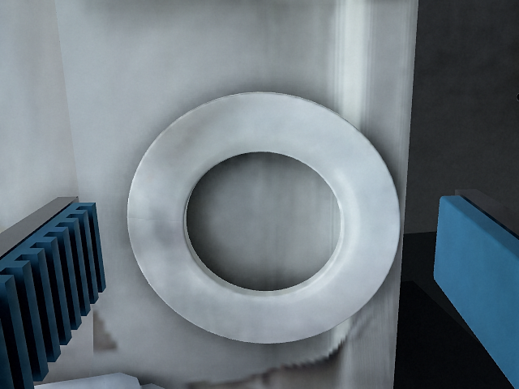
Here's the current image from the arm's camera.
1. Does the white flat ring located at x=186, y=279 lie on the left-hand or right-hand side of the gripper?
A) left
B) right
A
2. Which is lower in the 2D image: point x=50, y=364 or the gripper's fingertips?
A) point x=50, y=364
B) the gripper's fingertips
A
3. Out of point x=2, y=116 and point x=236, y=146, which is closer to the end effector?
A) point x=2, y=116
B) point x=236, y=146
B
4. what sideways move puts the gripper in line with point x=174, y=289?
0.7 inches left
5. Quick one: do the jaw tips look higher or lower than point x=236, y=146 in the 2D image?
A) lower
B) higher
A
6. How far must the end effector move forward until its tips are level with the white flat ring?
0.3 inches
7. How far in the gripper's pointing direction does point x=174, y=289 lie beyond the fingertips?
0.3 inches
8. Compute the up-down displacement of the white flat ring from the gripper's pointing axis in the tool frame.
0.4 inches down
